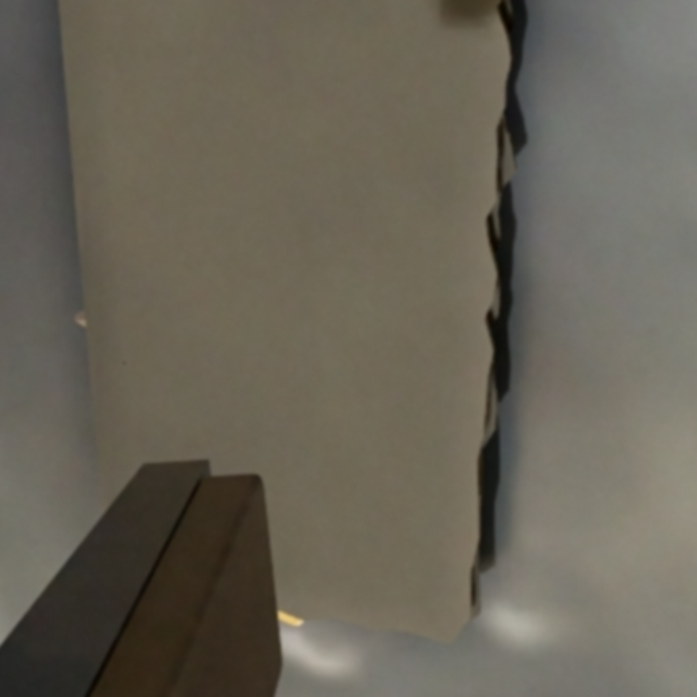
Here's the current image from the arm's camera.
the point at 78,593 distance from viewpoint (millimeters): 77
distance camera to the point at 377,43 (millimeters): 135
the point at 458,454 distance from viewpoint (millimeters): 150
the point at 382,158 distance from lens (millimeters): 139
